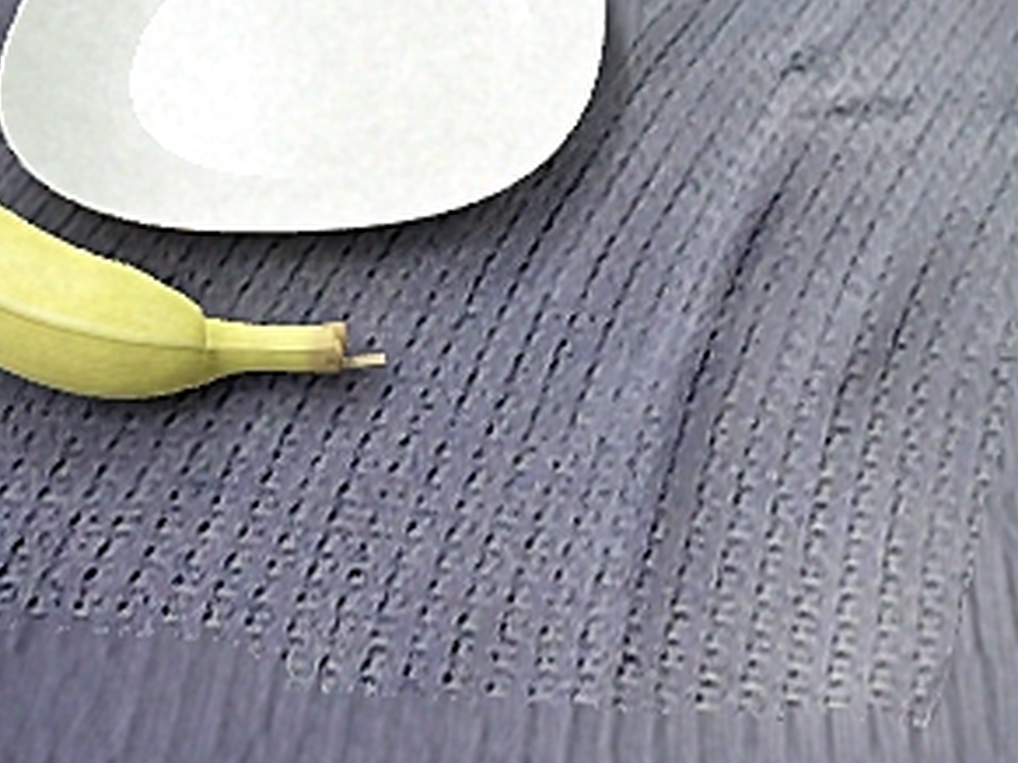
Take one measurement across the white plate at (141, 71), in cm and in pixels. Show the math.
Real size: about 20.1 cm
Edges: (4, 45), (600, 45)
Size in pixels = 600 - 4 = 596 px
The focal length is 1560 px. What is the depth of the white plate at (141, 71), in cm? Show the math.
Distance from the camera = focal length * real size / size in pixels = 1560 * 20.1 / 596 = 52.6 cm
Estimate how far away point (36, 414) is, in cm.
45.3
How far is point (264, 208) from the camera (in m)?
0.49
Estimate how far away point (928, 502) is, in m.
0.45
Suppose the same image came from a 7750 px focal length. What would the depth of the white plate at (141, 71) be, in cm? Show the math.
Distance from the camera = focal length * real size / size in pixels = 7750 * 20.1 / 596 = 261.4 cm
